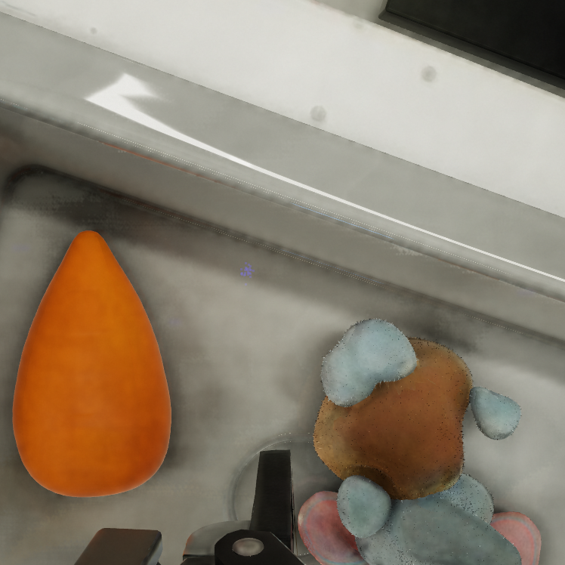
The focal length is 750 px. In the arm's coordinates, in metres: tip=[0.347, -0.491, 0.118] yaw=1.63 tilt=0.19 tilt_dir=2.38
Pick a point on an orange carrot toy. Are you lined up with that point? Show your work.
Orange carrot toy: at (109, 389)
Going straight down, the gripper lands at: (409, 443)
Offset right in the image: about -0.073 m
Offset up in the image: about 0.017 m
Image right, in the arm's axes = (cos(yaw), sin(yaw)) = (cos(1.63), sin(1.63)) = (-0.059, 0.998)
Image up, in the arm's axes = (-sin(yaw), cos(yaw)) = (-0.998, -0.059)
Move = offset right * image right + offset up * image up = -0.073 * (-0.059, 0.998) + 0.017 * (-0.998, -0.059) = (-0.013, -0.074) m
Target = tip + move = (0.347, -0.491) + (-0.013, -0.074) = (0.334, -0.565) m
Length of the move = sqrt((-0.013)^2 + (-0.074)^2) = 0.075 m
Lined up (within 0.02 m)? 0.075 >= 0.02, so no
